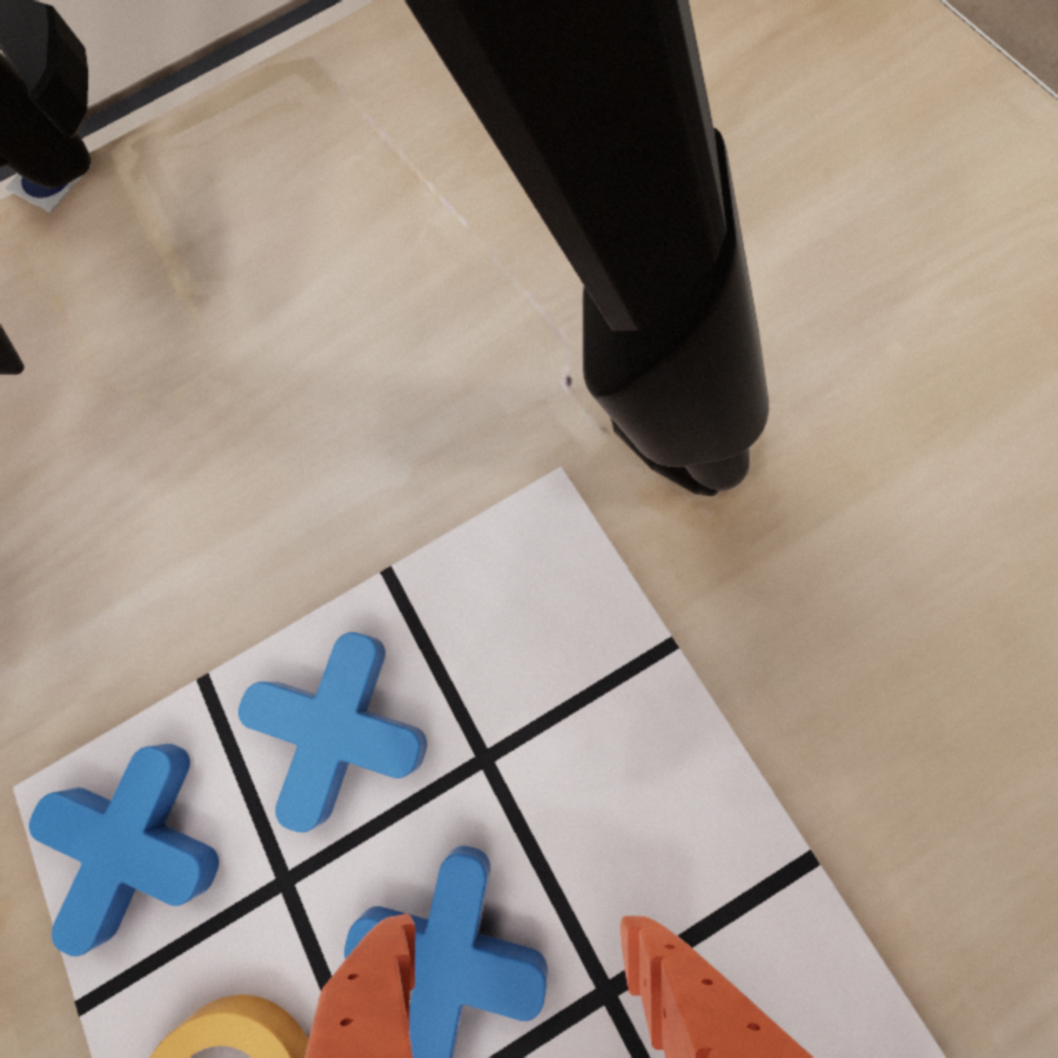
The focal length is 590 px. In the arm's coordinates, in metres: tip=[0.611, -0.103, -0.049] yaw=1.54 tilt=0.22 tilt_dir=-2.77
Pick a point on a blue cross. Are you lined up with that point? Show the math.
Blue cross: pixel (148, 853)
Where the gripper would land: (547, 874)
Gap right in the picture ≈ -0.099 m
Gap up in the picture ≈ 0.005 m
Picture right, in the arm's axes = (cos(yaw), sin(yaw)) = (cos(1.54), sin(1.54)) = (0.031, 1.000)
Picture up, in the arm's axes = (-sin(yaw), cos(yaw)) = (-1.000, 0.031)
Move = gap right × picture right + gap up × picture up = -0.099 × (0.031, 1.000) + 0.005 × (-1.000, 0.031) = (-0.008, -0.099) m
Target = tip + move = (0.611, -0.103) + (-0.008, -0.099) = (0.603, -0.202) m
Length of the move = √((-0.008)² + (-0.099)²) = 0.099 m
Lined up (within 0.02 m)? 0.099 ≥ 0.02, so no
